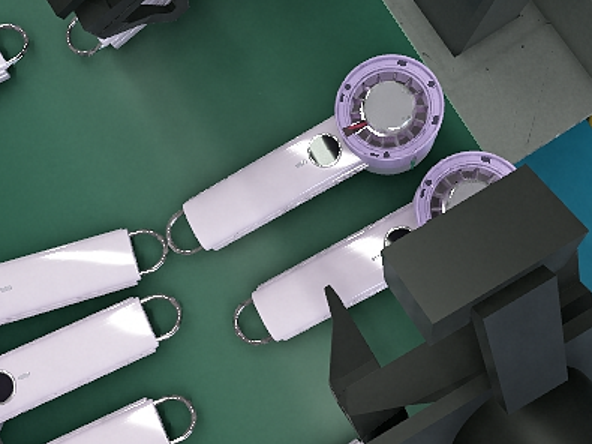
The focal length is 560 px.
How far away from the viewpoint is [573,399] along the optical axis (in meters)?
0.18

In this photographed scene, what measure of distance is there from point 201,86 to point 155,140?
52mm

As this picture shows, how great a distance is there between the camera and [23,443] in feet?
1.24

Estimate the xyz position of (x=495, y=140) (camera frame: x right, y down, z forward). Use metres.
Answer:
(0.303, -0.124, 0.878)

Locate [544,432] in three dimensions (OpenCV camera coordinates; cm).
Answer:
(7.4, 6.3, 16.9)

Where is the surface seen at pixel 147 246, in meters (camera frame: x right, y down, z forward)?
(-0.105, 0.018, 0.392)

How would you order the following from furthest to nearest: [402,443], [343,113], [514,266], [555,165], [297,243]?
[555,165]
[297,243]
[343,113]
[402,443]
[514,266]

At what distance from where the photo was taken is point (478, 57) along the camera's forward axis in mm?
898

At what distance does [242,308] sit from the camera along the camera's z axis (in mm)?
371

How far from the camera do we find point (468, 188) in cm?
32.5

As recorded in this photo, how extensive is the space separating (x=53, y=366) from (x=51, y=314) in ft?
0.17

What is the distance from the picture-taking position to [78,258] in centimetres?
36.2

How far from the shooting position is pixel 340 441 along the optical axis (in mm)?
373

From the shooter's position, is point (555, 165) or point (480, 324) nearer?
point (480, 324)

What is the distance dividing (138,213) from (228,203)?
0.07 m

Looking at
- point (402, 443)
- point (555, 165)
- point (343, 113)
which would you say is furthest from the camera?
point (555, 165)

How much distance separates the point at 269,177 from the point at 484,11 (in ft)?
1.79

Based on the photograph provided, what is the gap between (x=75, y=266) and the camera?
361 mm

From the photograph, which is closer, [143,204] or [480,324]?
[480,324]

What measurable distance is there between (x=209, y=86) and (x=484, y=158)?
197 millimetres

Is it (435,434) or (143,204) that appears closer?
(435,434)

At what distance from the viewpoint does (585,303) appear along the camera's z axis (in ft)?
0.71

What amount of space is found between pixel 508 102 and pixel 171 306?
0.69m
